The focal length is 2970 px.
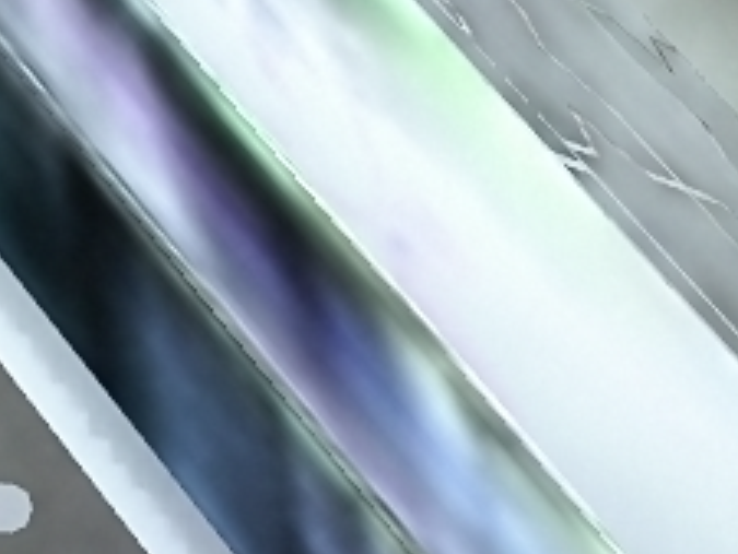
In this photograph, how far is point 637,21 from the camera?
3.484 feet

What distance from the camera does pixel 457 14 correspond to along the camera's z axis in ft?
2.590

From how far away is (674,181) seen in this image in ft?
2.775

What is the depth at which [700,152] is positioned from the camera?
3.044ft

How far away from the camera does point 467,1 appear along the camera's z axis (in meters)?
0.818

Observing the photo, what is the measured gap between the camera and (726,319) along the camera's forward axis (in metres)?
0.741

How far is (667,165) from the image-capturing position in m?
0.859

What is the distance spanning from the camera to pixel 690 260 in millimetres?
767
